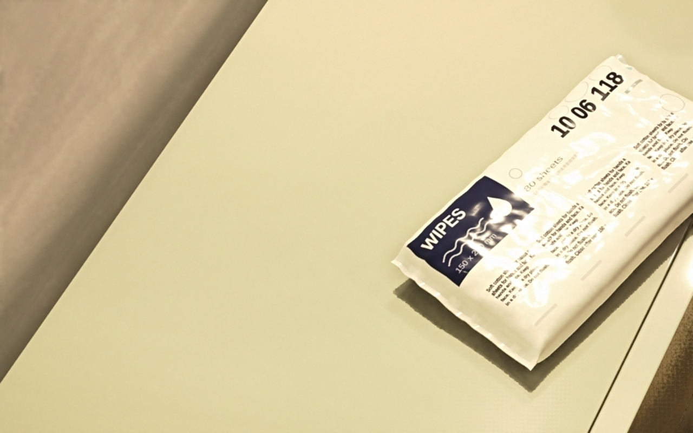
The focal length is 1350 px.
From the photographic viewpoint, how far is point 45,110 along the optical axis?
80.2 centimetres

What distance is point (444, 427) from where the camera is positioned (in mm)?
755

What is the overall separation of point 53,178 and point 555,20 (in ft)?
1.111

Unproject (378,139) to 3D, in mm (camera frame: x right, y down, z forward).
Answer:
(20, -49, 860)

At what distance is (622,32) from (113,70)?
1.073ft

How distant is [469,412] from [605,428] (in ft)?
0.245

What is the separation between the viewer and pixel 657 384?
0.780 metres

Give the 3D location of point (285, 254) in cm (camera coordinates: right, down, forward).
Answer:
(-3.8, 2.3, 82.7)

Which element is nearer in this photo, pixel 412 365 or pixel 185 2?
pixel 412 365

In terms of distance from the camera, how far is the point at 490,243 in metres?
0.757

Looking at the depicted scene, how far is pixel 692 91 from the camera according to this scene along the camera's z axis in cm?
84.4

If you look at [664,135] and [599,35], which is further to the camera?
[599,35]

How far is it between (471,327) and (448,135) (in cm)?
13.5

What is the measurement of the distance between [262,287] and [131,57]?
175 millimetres

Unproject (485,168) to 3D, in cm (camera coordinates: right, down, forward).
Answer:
(8.6, -3.0, 83.8)

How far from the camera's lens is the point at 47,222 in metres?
0.848

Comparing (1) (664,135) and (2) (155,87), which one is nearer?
(1) (664,135)

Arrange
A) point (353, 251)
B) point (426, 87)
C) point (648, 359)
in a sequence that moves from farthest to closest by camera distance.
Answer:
point (426, 87), point (353, 251), point (648, 359)

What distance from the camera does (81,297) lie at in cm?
83.2

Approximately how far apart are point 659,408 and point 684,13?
25.5 centimetres

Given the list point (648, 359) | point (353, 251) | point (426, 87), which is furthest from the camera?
point (426, 87)

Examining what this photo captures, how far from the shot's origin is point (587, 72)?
0.863 meters

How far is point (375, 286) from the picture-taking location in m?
0.807
